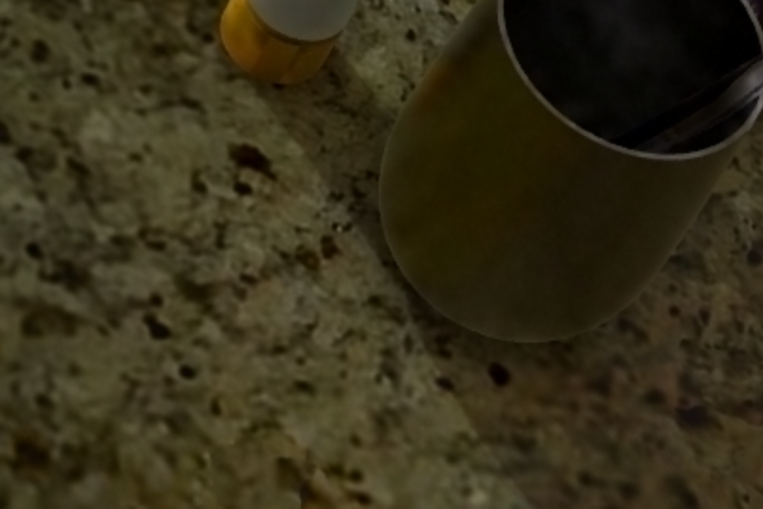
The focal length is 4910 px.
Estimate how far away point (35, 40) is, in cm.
137.5
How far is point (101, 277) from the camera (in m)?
1.339
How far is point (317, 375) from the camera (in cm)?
134.9
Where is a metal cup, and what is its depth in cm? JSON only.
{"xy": [576, 72], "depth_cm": 139.3}
